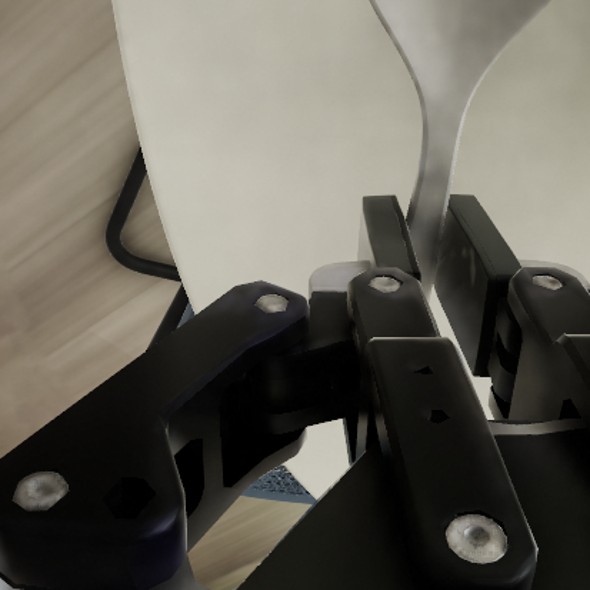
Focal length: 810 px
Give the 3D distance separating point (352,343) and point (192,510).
Straight line: 35 mm.
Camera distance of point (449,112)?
143 mm.
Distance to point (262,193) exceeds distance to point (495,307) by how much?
Approximately 95 mm.
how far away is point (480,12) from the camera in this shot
I'd say 135 mm.
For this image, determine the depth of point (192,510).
Its depth is about 112 mm.
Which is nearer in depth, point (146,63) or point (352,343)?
Point (352,343).
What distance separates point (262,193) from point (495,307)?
110 mm
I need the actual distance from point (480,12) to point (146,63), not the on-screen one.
About 94 mm apart.
